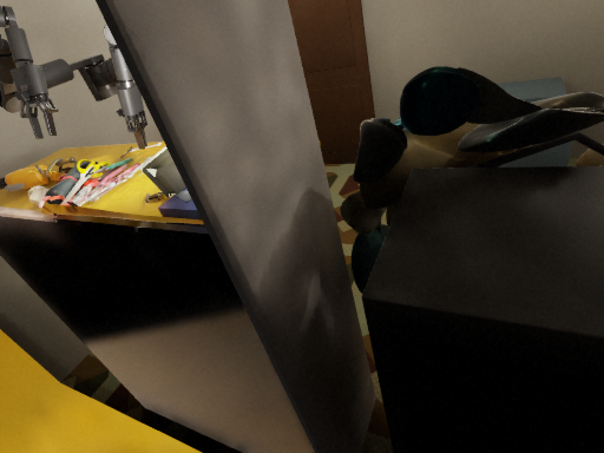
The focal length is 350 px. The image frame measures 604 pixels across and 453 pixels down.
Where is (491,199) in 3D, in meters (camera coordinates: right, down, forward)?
(0.455, -0.064, 0.841)

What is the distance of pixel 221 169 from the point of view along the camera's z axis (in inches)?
26.46

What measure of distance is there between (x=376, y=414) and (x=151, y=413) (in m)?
1.328

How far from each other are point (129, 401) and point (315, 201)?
6.541 feet

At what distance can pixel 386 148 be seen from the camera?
92.2 centimetres

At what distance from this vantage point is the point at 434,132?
0.884m

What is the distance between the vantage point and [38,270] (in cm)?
135.9

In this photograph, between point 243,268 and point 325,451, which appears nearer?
point 243,268

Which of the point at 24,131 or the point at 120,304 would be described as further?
the point at 24,131

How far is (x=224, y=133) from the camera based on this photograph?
2.212 feet

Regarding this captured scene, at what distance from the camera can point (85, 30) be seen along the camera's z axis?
8.041 feet

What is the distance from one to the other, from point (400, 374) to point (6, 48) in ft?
4.775

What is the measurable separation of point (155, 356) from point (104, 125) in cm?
196.7

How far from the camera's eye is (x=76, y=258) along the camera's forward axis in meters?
1.121

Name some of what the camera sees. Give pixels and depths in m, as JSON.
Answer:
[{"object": "yellow handled scissors", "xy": [83, 181], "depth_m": 1.068}, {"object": "blue carton", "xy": [181, 208], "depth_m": 0.718}]

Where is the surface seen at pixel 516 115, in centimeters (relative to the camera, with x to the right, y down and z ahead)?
(56.7, -29.5, 92.6)

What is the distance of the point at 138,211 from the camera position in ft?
2.819

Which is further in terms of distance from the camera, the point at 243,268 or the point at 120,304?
the point at 120,304
